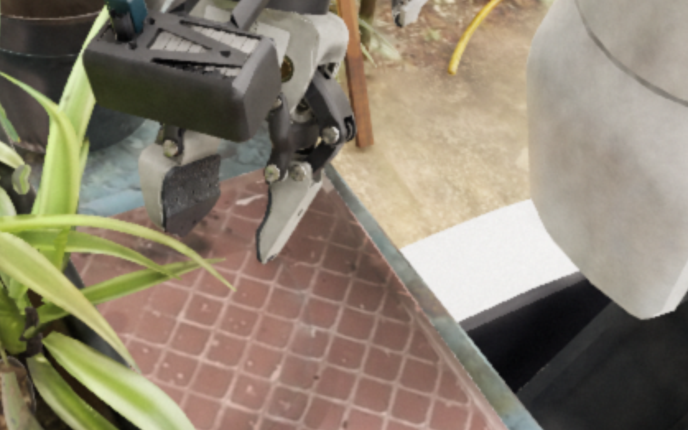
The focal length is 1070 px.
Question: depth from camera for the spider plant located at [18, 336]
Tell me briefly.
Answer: The camera is 477 mm from the spider plant located at [18, 336].

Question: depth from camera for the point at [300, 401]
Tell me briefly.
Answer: The camera is 629 mm from the point at [300, 401].

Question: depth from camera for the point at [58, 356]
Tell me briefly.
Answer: The camera is 441 mm from the point at [58, 356].

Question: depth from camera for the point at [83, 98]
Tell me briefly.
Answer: The camera is 512 mm from the point at [83, 98].

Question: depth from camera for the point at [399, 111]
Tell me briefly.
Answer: The camera is 1933 mm from the point at [399, 111].

